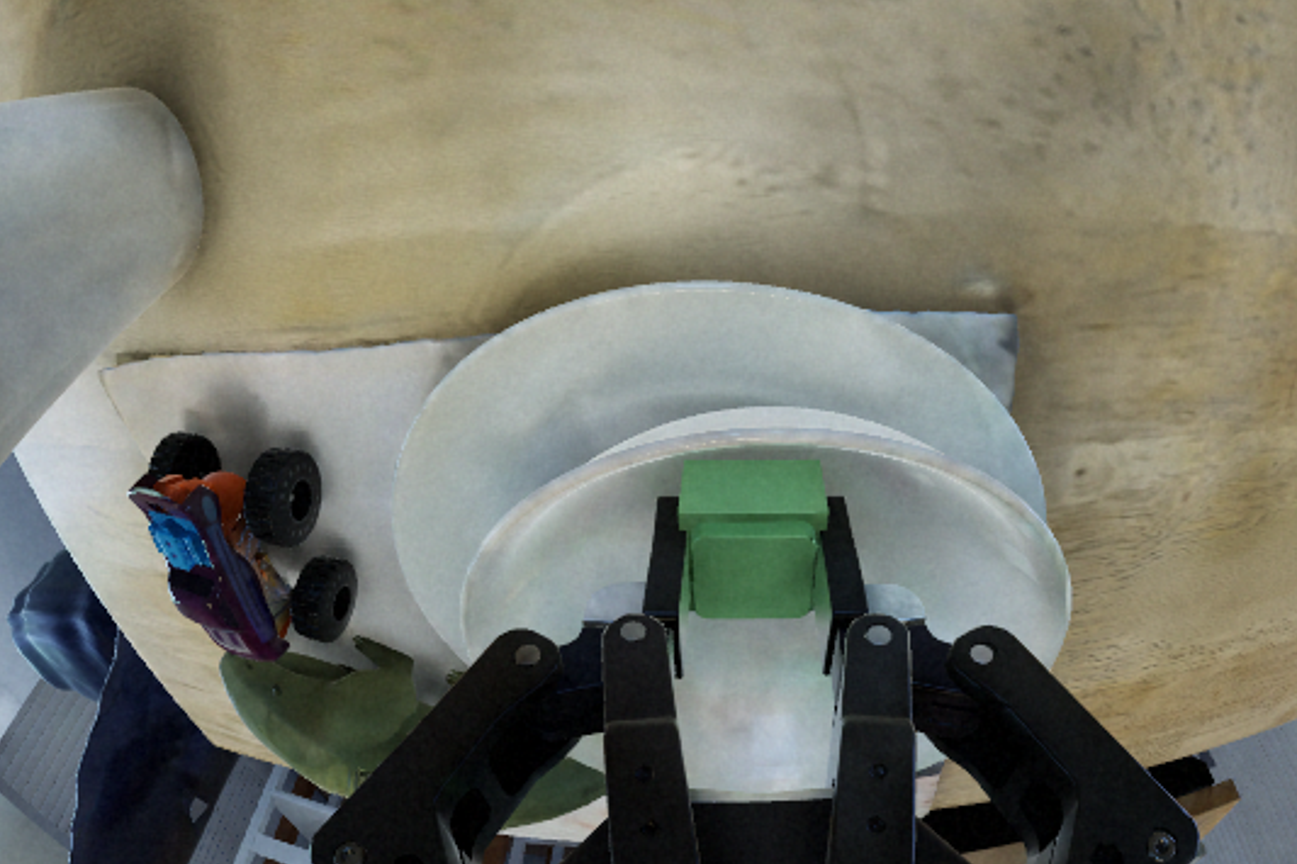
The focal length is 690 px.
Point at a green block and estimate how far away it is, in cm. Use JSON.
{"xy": [770, 536], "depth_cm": 13.8}
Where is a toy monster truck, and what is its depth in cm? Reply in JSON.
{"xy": [281, 485], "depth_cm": 15.3}
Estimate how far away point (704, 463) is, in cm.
15.6
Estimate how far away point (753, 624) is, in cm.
19.2
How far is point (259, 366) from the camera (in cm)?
15.7
